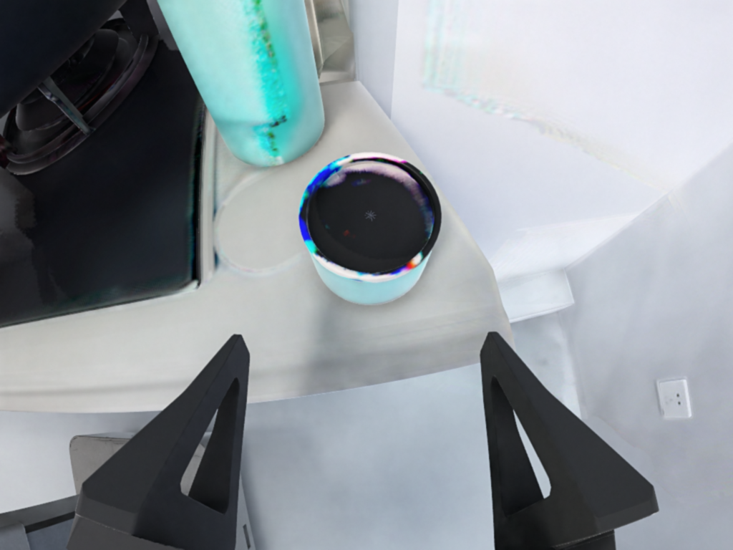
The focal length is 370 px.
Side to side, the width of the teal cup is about sixty-one millimetres.
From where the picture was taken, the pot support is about two hundred thirty-one millimetres away.
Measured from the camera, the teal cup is one hundred sixty millimetres away.
